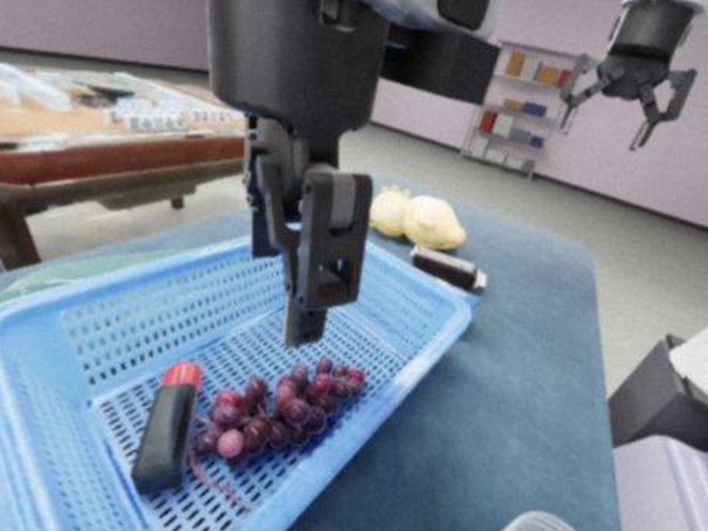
[INFO] depth at the yellow plush toy at (399, 217) (centimeters): 64.3
[INFO] depth at the spot at pixel (166, 379) (centimeters): 31.0
[INFO] depth at the red grapes at (237, 448) (centimeters): 26.8
